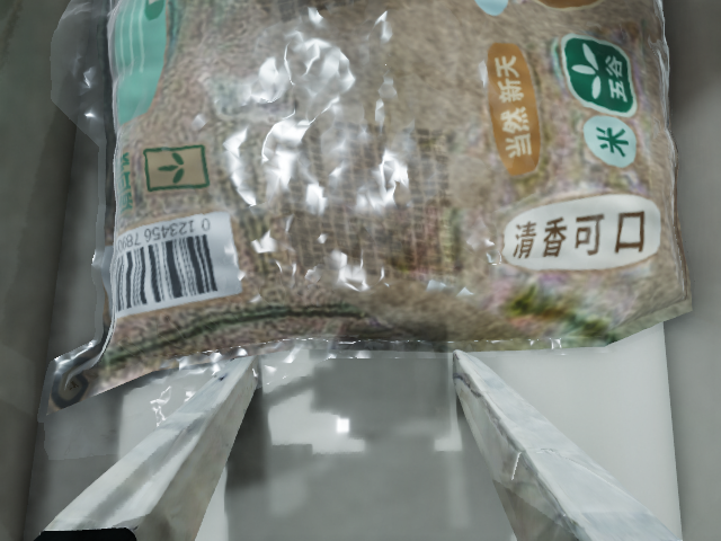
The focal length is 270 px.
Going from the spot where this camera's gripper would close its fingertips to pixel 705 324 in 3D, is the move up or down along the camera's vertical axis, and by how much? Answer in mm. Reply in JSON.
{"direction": "up", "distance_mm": 19}

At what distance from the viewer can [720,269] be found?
3.92 inches

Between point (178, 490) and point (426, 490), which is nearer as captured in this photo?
point (178, 490)

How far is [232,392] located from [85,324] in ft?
0.258

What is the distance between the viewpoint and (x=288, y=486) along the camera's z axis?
0.107m

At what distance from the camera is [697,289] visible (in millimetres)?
106

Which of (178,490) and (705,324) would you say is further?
(705,324)

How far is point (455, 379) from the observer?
0.108m

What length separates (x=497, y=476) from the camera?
0.247ft

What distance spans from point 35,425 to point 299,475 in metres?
0.107

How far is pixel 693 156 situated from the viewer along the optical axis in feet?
0.355

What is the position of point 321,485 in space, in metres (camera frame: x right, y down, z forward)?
(-0.016, 0.087, 0.107)

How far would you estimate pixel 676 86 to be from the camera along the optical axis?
114 mm

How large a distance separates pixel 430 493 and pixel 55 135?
0.704 feet

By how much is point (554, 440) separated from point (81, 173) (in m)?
0.199

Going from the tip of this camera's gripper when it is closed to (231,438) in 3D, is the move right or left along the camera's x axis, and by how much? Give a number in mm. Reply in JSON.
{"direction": "left", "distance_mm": 41}

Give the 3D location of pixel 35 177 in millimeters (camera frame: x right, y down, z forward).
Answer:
(-128, -37, 104)

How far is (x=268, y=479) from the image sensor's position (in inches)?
4.22

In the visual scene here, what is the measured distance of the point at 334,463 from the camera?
0.108 m

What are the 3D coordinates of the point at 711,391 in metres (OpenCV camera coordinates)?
(0.134, 0.046, 0.101)

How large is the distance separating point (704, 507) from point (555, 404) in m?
0.062

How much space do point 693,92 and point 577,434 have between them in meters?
0.149

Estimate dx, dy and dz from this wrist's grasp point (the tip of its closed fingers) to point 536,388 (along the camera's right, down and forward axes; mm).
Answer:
(76, 11, 1)

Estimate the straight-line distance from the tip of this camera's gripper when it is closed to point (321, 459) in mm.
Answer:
41

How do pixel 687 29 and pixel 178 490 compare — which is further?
pixel 687 29
